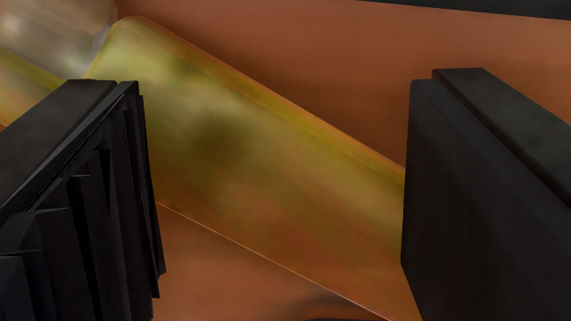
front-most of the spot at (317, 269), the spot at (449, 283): The spot at (449, 283).
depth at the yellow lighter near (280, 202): 3 inches.
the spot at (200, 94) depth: 3 inches.
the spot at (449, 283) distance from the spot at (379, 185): 1 inch.
